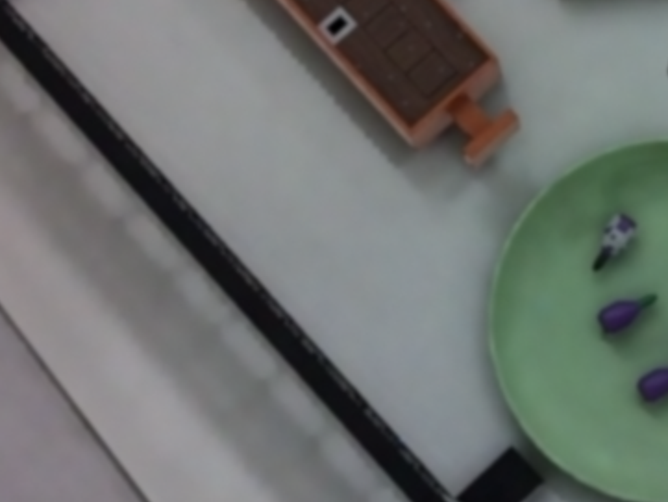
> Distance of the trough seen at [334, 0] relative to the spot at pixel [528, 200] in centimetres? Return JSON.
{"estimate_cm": 15.2}
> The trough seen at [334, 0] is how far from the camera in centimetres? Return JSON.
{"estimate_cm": 114.0}
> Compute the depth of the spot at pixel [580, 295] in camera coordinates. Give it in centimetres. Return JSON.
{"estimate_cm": 112.8}
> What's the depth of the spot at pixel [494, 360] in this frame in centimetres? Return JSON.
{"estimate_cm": 110.3}
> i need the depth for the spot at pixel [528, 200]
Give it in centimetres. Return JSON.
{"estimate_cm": 114.4}
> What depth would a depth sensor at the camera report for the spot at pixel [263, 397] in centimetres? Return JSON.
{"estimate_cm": 114.7}
